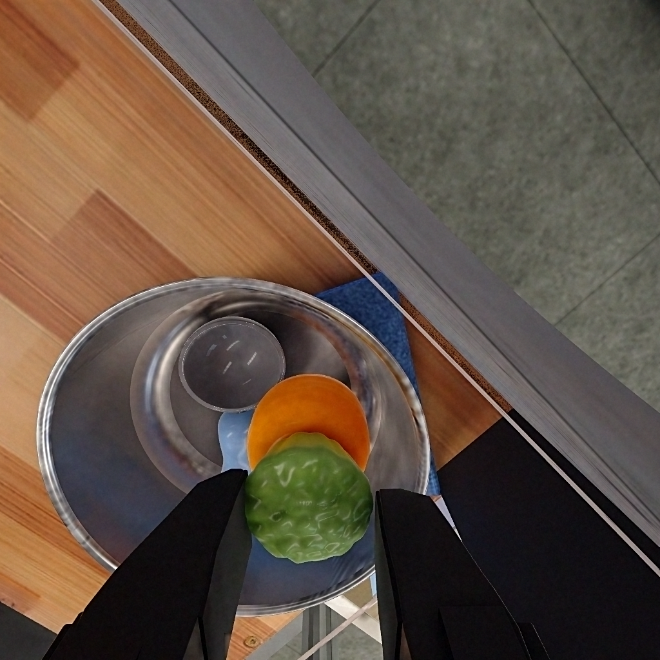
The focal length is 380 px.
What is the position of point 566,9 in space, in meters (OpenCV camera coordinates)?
(0.357, -0.483, 0.578)

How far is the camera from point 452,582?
6.4 cm

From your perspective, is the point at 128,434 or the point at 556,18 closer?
the point at 128,434

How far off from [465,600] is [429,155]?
671mm

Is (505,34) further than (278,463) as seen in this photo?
Yes

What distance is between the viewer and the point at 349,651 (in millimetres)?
921

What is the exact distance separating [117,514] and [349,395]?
0.091 meters

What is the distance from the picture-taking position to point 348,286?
0.476 feet

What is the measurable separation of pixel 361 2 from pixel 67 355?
68.8cm

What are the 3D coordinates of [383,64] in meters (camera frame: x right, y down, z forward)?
(0.082, -0.409, 0.590)

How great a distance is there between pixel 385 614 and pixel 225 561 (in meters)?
0.032

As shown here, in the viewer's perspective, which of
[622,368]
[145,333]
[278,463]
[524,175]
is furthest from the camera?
[622,368]

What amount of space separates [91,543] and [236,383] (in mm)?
67

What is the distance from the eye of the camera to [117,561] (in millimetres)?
124

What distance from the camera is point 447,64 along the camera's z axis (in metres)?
0.593

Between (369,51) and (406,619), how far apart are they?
70.8 cm

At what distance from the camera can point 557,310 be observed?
0.705 m

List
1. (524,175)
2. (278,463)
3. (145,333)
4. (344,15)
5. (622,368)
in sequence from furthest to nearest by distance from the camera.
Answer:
(622,368)
(524,175)
(344,15)
(145,333)
(278,463)

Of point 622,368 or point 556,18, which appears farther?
point 622,368

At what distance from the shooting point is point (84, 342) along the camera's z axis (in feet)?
0.336

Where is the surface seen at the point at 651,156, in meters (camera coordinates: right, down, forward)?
(0.537, -0.289, 0.637)

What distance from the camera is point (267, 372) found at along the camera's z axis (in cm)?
14.8

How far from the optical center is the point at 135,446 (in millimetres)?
148
